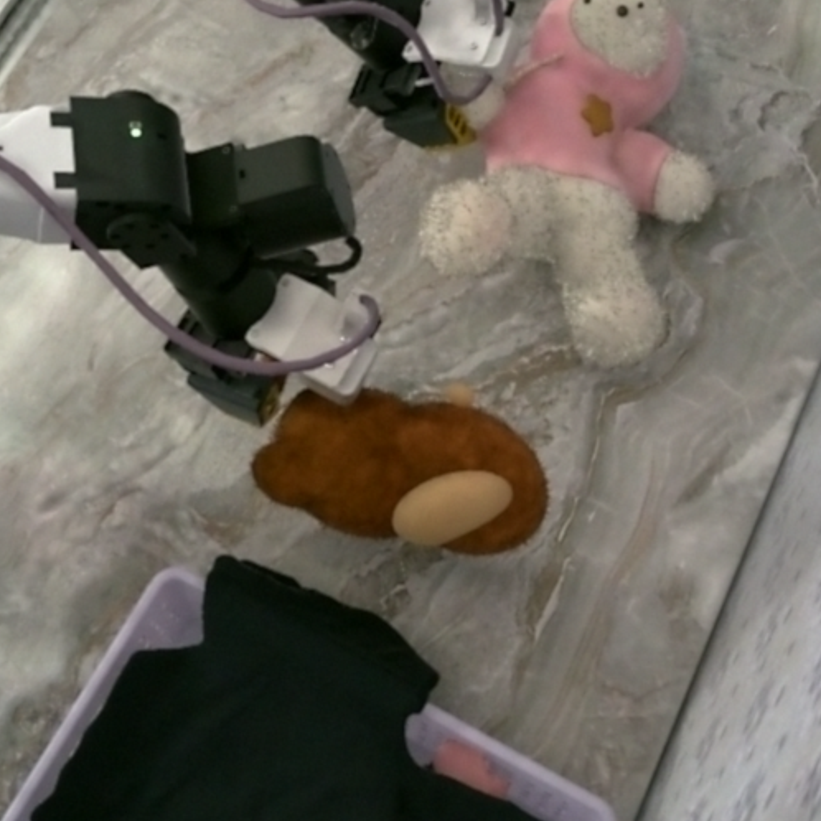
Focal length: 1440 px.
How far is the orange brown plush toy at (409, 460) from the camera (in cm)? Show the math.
Physical span ≈ 18.3 cm
Edge pixels: (269, 436), (547, 485)
Apparent span = √((547 - 269)² + (485 - 436)²) = 282 px
Depth = focal length × physical span / apparent span = 1440 × 18.3 / 282 = 93.4 cm
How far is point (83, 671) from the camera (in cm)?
102.3
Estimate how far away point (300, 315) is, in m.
0.911
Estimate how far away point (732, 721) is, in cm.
78.6
